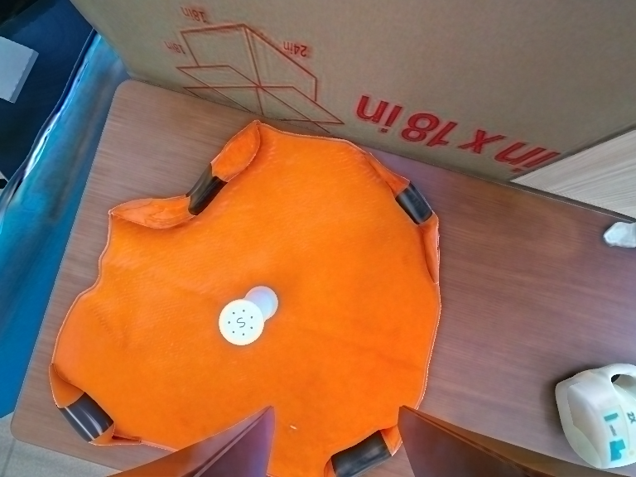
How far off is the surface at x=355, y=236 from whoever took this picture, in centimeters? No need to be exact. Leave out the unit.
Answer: 19
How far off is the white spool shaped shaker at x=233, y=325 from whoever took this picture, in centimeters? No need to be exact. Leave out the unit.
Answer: 14
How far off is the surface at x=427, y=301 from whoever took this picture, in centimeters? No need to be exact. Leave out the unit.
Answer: 18
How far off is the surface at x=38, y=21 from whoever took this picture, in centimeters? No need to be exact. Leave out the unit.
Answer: 42
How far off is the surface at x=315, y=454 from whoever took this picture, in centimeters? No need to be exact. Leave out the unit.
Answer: 18
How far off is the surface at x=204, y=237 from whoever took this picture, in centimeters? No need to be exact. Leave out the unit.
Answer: 19
